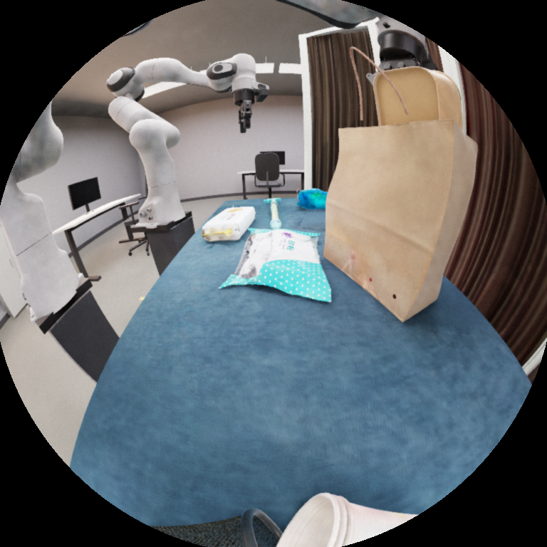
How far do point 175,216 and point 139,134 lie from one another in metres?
0.320

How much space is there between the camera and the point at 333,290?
0.290 m

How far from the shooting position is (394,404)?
0.130 metres

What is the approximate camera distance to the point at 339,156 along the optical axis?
0.278 metres

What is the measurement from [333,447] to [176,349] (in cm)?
19.4

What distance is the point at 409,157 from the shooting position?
0.154 meters

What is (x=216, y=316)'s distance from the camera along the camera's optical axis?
9.72 inches

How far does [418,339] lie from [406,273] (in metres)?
0.089

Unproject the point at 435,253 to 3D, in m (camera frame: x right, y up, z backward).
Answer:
(0.181, 0.023, -0.163)

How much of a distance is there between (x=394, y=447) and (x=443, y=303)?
0.259m

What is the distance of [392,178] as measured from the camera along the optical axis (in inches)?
7.53

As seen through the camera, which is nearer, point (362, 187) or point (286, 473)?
point (286, 473)

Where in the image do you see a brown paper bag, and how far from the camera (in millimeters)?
[384, 233], 219 millimeters

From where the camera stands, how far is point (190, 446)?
0.107m

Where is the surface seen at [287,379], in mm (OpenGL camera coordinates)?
(14, -104, -170)

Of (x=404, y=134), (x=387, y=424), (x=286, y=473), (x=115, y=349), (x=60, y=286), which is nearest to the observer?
(x=286, y=473)

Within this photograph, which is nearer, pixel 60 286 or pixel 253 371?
pixel 253 371

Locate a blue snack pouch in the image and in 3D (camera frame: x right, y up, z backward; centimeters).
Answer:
(308, 200), at (13.3, 27.6, -69.0)

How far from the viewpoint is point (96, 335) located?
305mm
